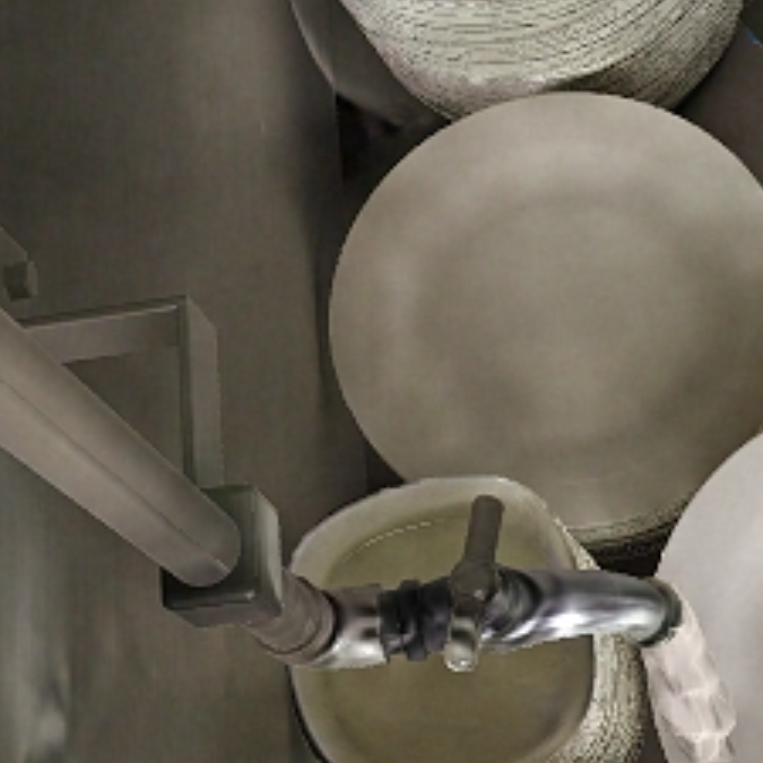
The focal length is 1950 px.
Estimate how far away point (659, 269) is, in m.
1.061
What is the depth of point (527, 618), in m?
0.607
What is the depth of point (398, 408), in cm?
103.7
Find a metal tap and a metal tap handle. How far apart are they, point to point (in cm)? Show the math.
Metal tap: at (520, 608), depth ≈ 60.3 cm
Metal tap handle: at (466, 618), depth ≈ 57.6 cm
Offset in the image plane ≈ 1.8 cm
Depth offset = 60.3 − 57.6 = 2.7 cm
Straight-line distance = √(offset in the image plane² + depth offset²) = √(1.8² + 2.7²) = 3.2 cm
